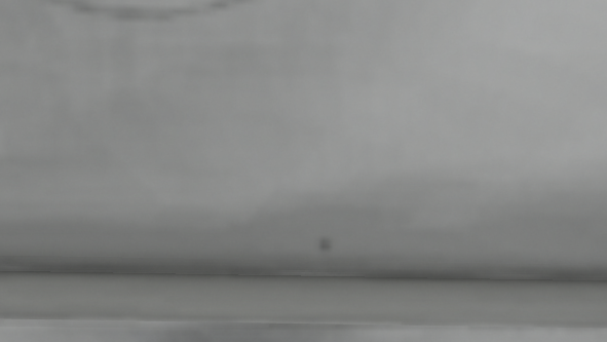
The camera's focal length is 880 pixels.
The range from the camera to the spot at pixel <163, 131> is 102 millimeters.
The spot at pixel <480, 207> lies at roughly 106 millimeters from the camera.
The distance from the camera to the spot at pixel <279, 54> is 100 millimeters.
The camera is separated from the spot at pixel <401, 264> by 108 millimeters.
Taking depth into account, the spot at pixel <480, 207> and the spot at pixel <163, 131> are 39 millimeters apart.
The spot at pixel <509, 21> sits 100 millimeters from the camera.
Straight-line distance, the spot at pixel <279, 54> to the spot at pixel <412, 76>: 15 millimeters.
